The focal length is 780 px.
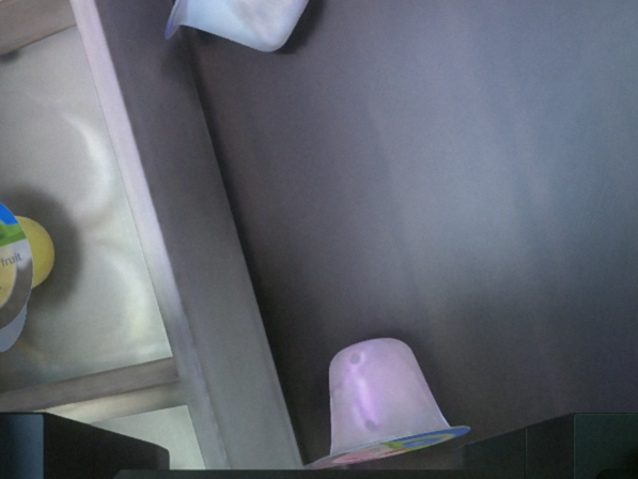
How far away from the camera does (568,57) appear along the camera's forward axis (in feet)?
0.745

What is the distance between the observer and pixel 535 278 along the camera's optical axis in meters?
0.239

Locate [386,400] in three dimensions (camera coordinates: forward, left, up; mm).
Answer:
(227, -20, -47)

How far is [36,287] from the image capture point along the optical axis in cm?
29.7

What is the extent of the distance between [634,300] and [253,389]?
121mm

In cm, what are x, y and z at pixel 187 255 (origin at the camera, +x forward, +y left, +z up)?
(23.5, 4.0, -0.5)

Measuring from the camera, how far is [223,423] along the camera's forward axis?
0.231 metres

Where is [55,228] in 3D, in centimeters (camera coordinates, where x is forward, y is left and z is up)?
(29.0, 9.9, 0.4)

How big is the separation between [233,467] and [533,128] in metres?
0.135

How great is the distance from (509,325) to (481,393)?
2.5cm

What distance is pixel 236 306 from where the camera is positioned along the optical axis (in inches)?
10.09

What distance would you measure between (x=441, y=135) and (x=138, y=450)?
0.436 feet

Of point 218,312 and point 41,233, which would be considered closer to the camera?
point 218,312

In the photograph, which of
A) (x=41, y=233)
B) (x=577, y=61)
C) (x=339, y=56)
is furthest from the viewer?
(x=41, y=233)

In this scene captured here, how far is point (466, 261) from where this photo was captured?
246 mm

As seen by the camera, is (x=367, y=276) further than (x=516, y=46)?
Yes

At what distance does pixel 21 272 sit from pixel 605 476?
20.0cm

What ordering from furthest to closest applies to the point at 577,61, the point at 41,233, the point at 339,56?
the point at 41,233 > the point at 339,56 > the point at 577,61

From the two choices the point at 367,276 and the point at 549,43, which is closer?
the point at 549,43

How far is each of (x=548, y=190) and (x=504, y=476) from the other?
0.105 m

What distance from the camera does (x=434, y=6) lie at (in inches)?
9.35

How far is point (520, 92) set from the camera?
233 millimetres

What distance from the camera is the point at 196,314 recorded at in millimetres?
231
